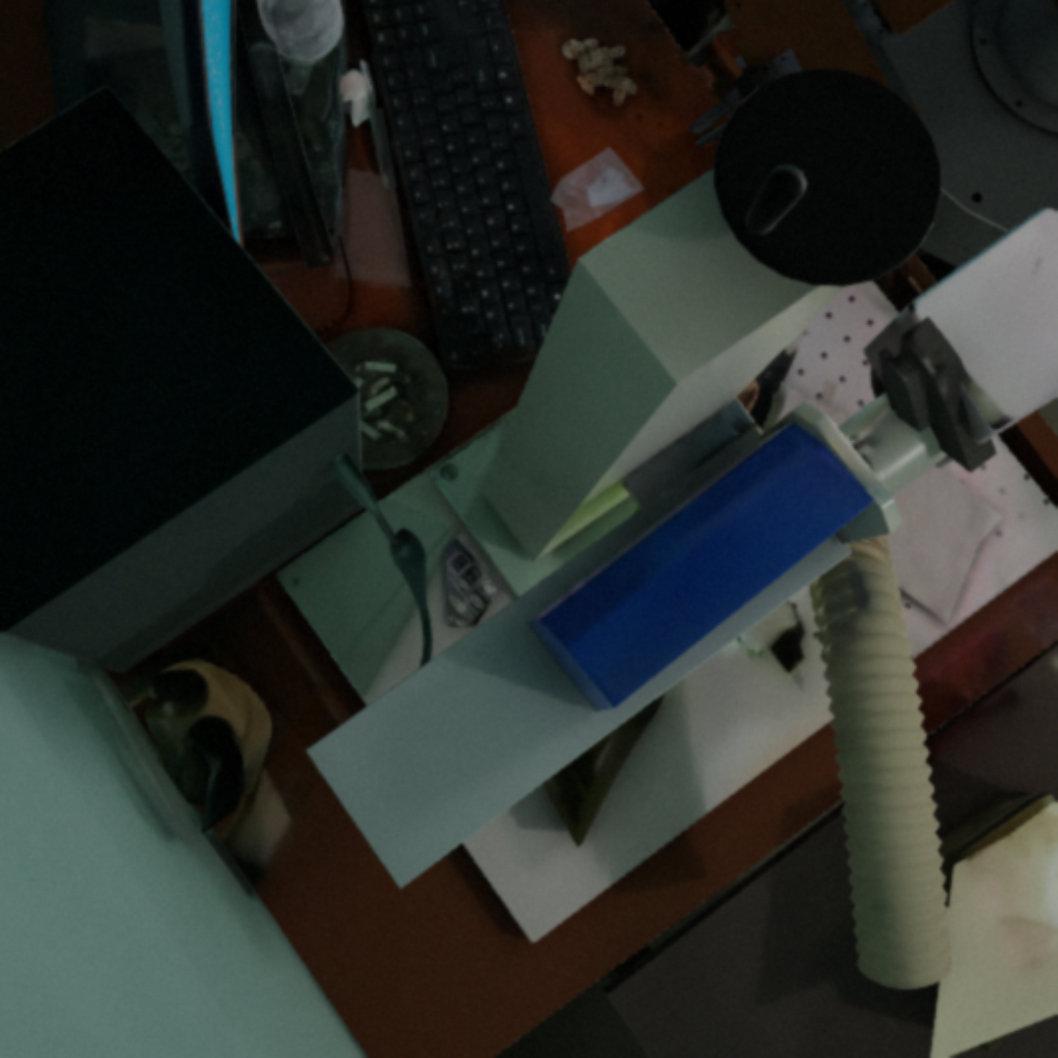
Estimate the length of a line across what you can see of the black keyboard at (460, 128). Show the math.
Physical size ≈ 12.8 cm
Edge pixels: (391, 144), (532, 112)
Size in pixels = √((532 − 391)² + (144 − 112)²) = 145 px
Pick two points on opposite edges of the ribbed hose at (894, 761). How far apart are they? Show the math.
Physical size ≈ 5.9 cm
Edge pixels: (840, 769), (925, 758)
Size in pixels = √((925 − 840)² + (769 − 758)²) = 86 px
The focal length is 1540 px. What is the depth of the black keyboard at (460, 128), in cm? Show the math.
Depth = focal length × physical size / size in pixels = 1540 × 12.8 / 145 = 135.9 cm
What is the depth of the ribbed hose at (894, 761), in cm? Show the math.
Depth = focal length × physical size / size in pixels = 1540 × 5.9 / 86 = 105.7 cm
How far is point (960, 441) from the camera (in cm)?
95.8
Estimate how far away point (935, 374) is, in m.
0.937
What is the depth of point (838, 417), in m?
1.271
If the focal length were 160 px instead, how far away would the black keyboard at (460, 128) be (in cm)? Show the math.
Depth = focal length × physical size / size in pixels = 160 × 12.8 / 145 = 14.1 cm
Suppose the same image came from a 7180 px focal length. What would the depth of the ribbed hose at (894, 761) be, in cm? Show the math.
Depth = focal length × physical size / size in pixels = 7180 × 5.9 / 86 = 492.6 cm
